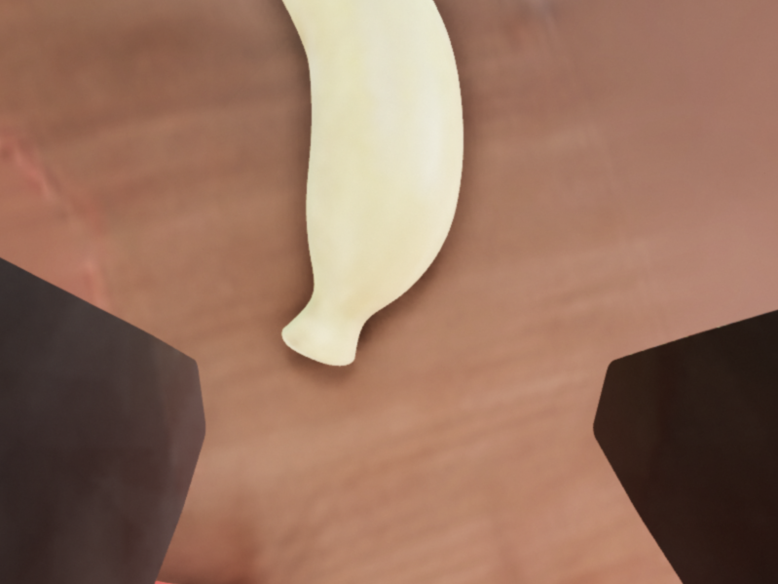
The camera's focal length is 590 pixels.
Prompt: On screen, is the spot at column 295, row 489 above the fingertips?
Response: No.

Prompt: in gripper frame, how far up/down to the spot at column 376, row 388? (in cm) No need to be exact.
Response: The gripper's vertical error to the spot at column 376, row 388, expressed in its own frame, is 4 cm down.

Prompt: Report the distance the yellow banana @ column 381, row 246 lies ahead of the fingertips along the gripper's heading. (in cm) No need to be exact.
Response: Roughly 4 cm.

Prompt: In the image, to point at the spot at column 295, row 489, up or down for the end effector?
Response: Shift down, then it points at the spot at column 295, row 489.

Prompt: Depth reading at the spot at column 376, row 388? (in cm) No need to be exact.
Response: Roughly 14 cm from the viewpoint.

